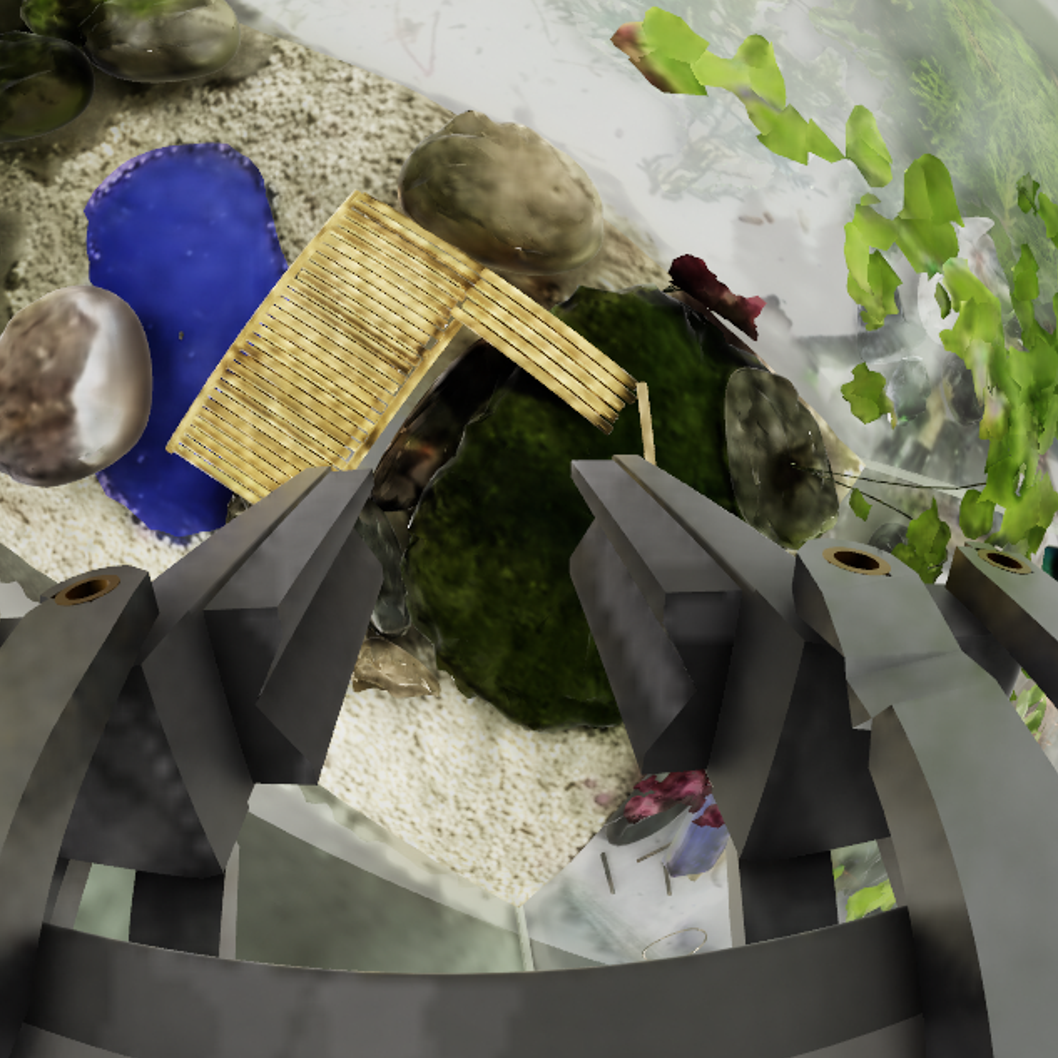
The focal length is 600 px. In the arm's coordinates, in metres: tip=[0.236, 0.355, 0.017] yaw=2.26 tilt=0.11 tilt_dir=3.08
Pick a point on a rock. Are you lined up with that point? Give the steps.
Rock: at (81, 343)
Spot straight below the gripper: (455, 464)
Offset right in the image ≈ -0.121 m
Offset up in the image ≈ 0.054 m
Image right, in the arm's axes = (cos(yaw), sin(yaw)) = (cos(2.26), sin(2.26)) = (-0.636, 0.772)
Image up, in the arm's axes = (-sin(yaw), cos(yaw)) = (-0.772, -0.636)
Move = offset right × image right + offset up × image up = -0.121 × (-0.636, 0.772) + 0.054 × (-0.772, -0.636) = (0.035, -0.128) m
New position = tip + move = (0.236, 0.355) + (0.035, -0.128) = (0.271, 0.227) m
Distance to move = √(0.035² + (-0.128)²) = 0.133 m
Lined up (within 0.02 m)? 0.133 ≥ 0.02, so no
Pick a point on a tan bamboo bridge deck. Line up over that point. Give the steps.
Tan bamboo bridge deck: at (375, 283)
Spot straight below the gripper: (455, 464)
Offset right in the image ≈ -0.020 m
Offset up in the image ≈ 0.057 m
Image right, in the arm's axes = (cos(yaw), sin(yaw)) = (cos(2.26), sin(2.26)) = (-0.636, 0.772)
Image up, in the arm's axes = (-sin(yaw), cos(yaw)) = (-0.772, -0.636)
Move = offset right × image right + offset up × image up = -0.020 × (-0.636, 0.772) + 0.057 × (-0.772, -0.636) = (-0.031, -0.052) m
New position = tip + move = (0.236, 0.355) + (-0.031, -0.052) = (0.205, 0.303) m
Distance to move = √((-0.031)² + (-0.052)²) = 0.061 m
Already lined up (within 0.02 m)? 0.061 ≥ 0.02, so no
